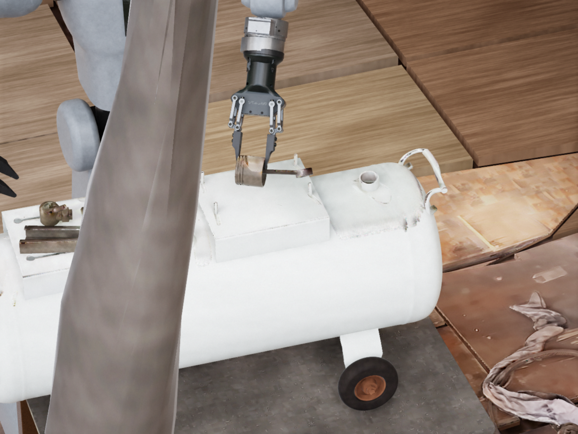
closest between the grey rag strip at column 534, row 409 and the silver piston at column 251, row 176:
The silver piston.
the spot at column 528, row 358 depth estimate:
5.4 meters.
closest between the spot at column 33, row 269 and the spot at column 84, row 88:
The spot at column 33, row 269.
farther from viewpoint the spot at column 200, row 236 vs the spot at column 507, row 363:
The spot at column 507, row 363.
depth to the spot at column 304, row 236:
4.0 meters.
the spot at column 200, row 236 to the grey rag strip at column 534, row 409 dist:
1.5 meters.
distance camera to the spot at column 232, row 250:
4.0 meters.
